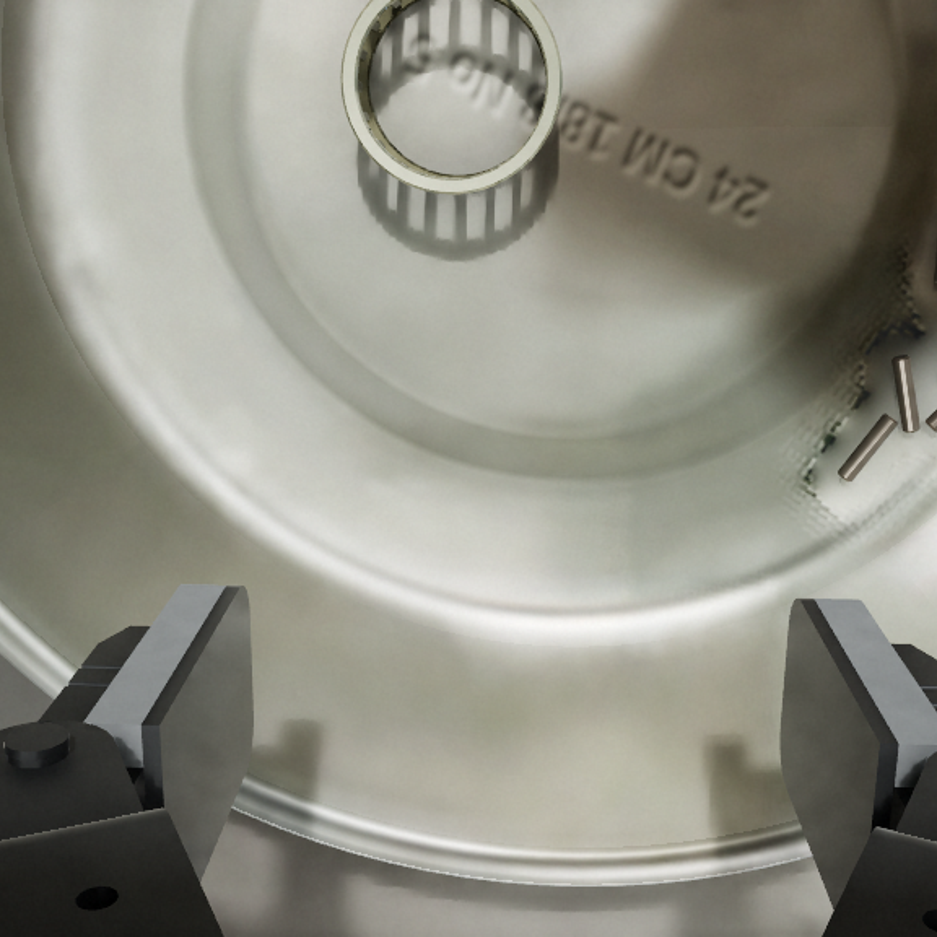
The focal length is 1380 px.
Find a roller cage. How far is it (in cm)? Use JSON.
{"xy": [357, 62], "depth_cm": 20.7}
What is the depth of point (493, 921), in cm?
26.8
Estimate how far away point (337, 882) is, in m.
0.268
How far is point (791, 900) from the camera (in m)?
0.265
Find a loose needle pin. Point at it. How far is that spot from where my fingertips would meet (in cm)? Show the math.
Where the fingertips would meet: at (517, 678), depth ≈ 15.3 cm
Loose needle pin: at (867, 448), depth ≈ 23.7 cm
Ahead = object depth - fingertip depth = 23.7 - 15.3 = 8.4 cm
Right of the fingertips ≈ 6.2 cm
Down from the fingertips ≈ -2.7 cm
Distance = √(ahead² + right² + down²) = √(8.4² + 6.2² + (-2.7)²) = 10.8 cm
